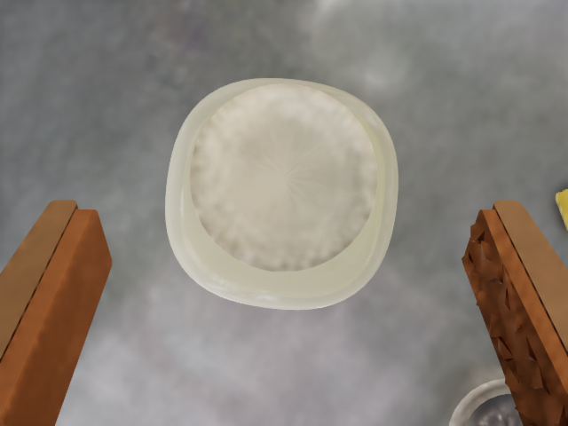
Q1. what depth is the point at (80, 35) at
Report lengths in inches. Return JSON.
A1. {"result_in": 10.4}

Q2. does the camera sit more than 4.6 in from the point at (166, 406)
Return JSON.
A2. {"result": true}

Q3. Which of these is closer to the viewer: the point at (55, 366) or the point at (236, 348)? Return JSON.
A3. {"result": "point at (55, 366)"}

Q4. distance camera the point at (469, 25)
Report lengths in inches. Return JSON.
A4. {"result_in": 10.3}

Q5. Estimate depth: the point at (513, 30). Report lengths in inches. Return JSON.
A5. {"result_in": 10.3}

Q6. How far from the point at (166, 406) is the point at (469, 25) in inches? Return JSON.
A6. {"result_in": 9.7}

Q7. Find the depth of the point at (406, 160). Report lengths in inches. Return JSON.
A7. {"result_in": 10.3}

